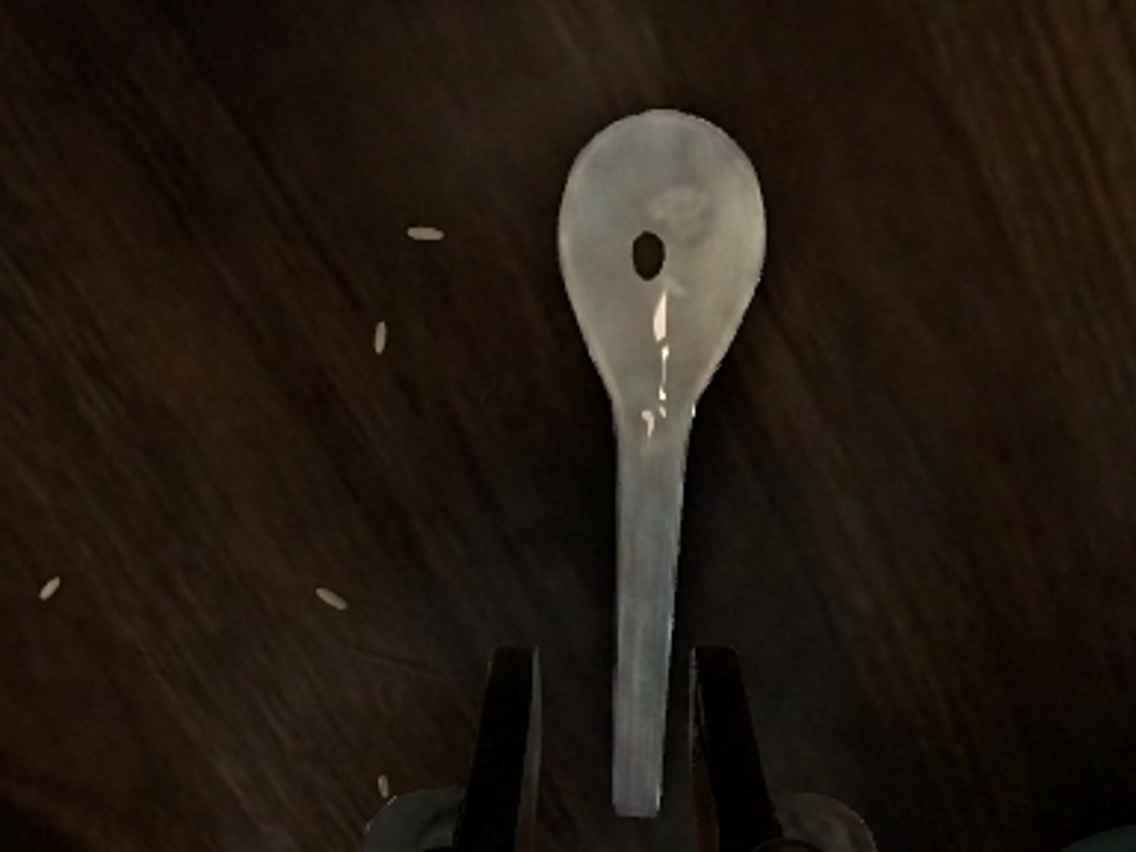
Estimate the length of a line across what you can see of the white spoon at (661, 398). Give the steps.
Physical size ≈ 13.7 cm
Opposite edges: (661, 110), (661, 780)
Apparent size = 780 - 110 = 670 px
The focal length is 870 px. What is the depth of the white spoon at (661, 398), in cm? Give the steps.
Distance = focal length · physical size / apparent size = 870 · 13.7 / 670 = 17.8 cm
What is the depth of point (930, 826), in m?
0.198
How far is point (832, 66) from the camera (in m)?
0.154
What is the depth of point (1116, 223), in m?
0.161
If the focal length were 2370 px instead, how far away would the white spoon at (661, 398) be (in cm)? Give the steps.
Distance = focal length · physical size / apparent size = 2370 · 13.7 / 670 = 48.5 cm
